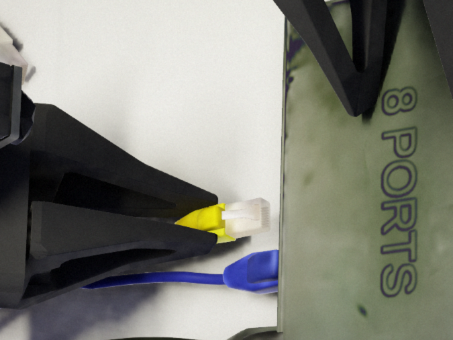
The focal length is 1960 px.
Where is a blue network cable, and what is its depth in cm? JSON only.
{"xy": [196, 279], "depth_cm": 73.1}
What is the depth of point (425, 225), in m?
0.67
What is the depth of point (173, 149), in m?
0.77
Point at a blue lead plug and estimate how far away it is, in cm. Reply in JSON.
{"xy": [245, 271], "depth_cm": 71.4}
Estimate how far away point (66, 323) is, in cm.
77.6
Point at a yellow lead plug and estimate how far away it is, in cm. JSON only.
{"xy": [225, 223], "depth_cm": 72.5}
